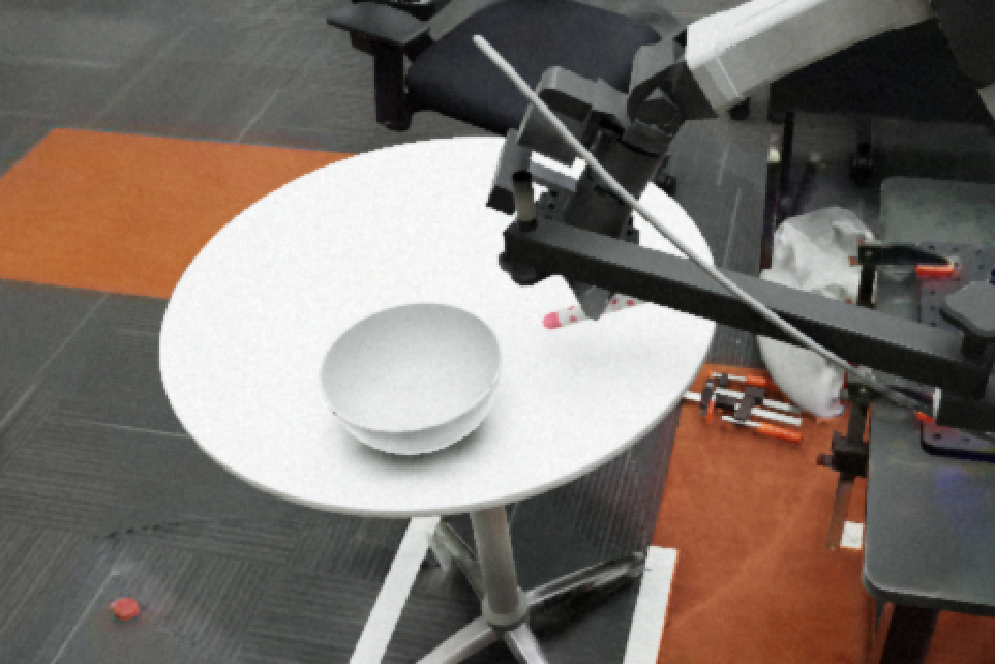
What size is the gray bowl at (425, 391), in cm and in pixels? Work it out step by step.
True span ≈ 17.2 cm
Edges: (319, 378), (500, 378)
Span in the image = 500 - 319 = 181 px
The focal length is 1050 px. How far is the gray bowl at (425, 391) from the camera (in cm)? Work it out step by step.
Distance = focal length × true span / span in the image = 1050 × 17.2 / 181 = 99.8 cm
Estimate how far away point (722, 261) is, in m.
2.33
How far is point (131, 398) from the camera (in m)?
2.09
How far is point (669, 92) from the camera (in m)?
0.83
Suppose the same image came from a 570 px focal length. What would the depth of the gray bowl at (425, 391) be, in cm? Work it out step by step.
Distance = focal length × true span / span in the image = 570 × 17.2 / 181 = 54.2 cm
